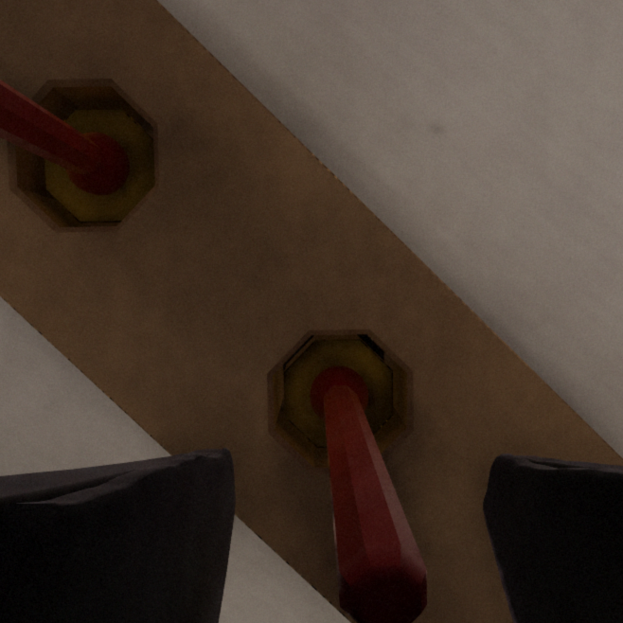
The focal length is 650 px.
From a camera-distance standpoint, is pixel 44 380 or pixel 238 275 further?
pixel 44 380

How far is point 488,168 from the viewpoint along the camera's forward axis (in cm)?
15.7

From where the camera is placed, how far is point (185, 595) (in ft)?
0.193

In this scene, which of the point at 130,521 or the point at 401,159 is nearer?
the point at 130,521

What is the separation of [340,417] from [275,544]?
0.041m

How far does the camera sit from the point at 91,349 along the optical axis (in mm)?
114

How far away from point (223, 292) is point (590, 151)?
10.0 centimetres

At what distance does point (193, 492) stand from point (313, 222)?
2.46 inches

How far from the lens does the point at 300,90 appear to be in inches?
6.16

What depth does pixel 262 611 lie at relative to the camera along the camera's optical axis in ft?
0.530

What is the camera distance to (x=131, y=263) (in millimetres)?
114

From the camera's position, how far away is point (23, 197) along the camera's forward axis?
4.49 inches

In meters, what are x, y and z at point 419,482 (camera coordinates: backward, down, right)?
(-0.115, 0.031, 0.020)

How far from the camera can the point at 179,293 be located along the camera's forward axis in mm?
114

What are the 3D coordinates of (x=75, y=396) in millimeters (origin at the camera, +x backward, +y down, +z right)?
(-160, 21, -58)

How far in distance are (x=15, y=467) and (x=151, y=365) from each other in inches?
2.78

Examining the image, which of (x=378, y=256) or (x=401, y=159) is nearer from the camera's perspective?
(x=378, y=256)
